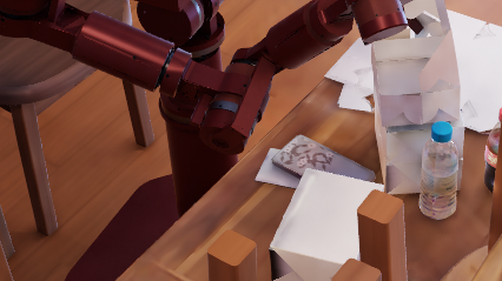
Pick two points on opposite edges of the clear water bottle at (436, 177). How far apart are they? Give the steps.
True span ≈ 5.3 cm
Edge pixels: (421, 177), (456, 179)
Apparent span = √((456 − 421)² + (179 − 177)²) = 35 px
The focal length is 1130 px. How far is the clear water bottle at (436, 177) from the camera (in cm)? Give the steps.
Distance = focal length × true span ÷ apparent span = 1130 × 5.3 ÷ 35 = 171.1 cm
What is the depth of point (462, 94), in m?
1.995
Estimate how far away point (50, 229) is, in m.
2.754
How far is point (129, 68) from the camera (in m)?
1.525
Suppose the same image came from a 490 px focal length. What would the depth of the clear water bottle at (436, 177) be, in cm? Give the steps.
Distance = focal length × true span ÷ apparent span = 490 × 5.3 ÷ 35 = 74.2 cm
